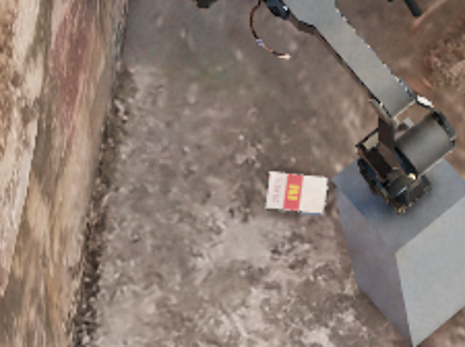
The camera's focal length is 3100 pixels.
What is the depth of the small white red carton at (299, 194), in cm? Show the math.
True size ≈ 9.2 cm
Opposite edges: (268, 191), (326, 197)
Apparent size = √((326 - 268)² + (197 - 191)²) = 58 px
Distance from the camera = focal length × true size / apparent size = 3100 × 9.2 / 58 = 491.7 cm
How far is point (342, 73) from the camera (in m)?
4.977
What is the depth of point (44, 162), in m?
4.617
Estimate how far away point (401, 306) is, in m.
4.600
